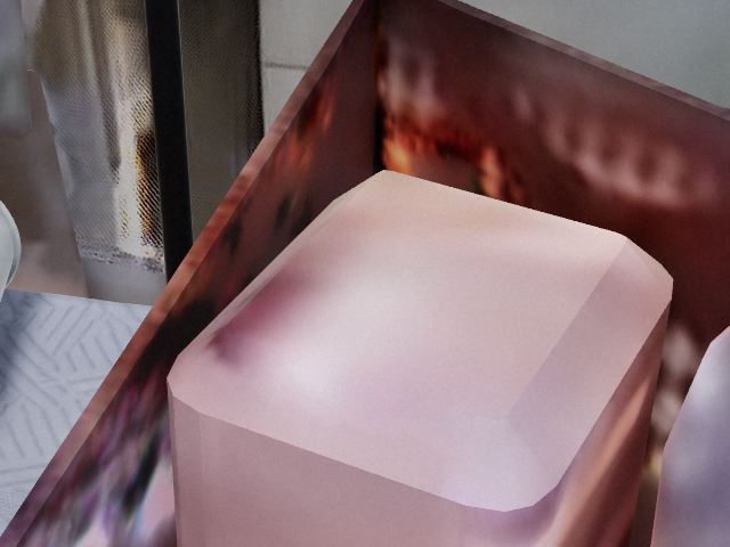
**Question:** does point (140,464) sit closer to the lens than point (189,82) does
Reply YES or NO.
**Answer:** YES

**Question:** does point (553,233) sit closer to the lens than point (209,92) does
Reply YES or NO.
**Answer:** YES

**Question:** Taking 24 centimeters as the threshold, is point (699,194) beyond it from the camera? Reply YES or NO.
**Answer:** YES

